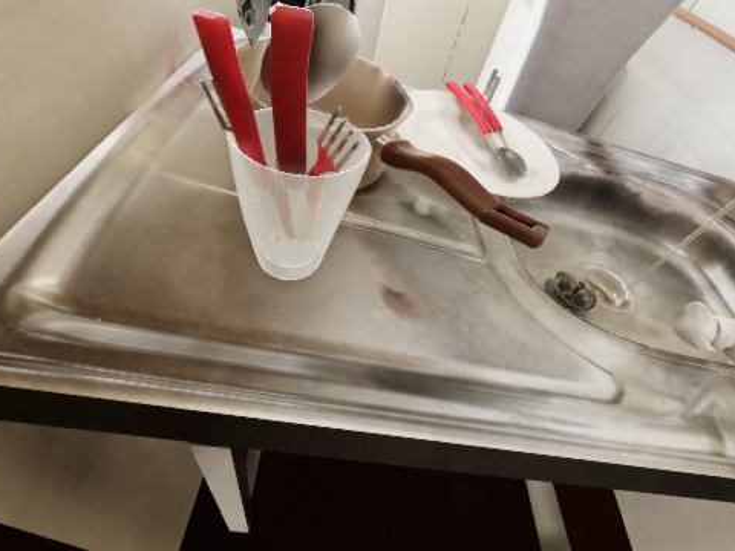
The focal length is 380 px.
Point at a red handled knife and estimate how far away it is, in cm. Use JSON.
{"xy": [242, 120], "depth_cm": 20.1}
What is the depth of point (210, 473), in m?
0.277
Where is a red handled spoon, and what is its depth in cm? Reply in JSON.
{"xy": [515, 167], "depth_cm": 49.3}
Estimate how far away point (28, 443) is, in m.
0.308
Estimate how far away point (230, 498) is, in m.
0.340
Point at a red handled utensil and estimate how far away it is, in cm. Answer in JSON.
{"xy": [288, 140], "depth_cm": 19.6}
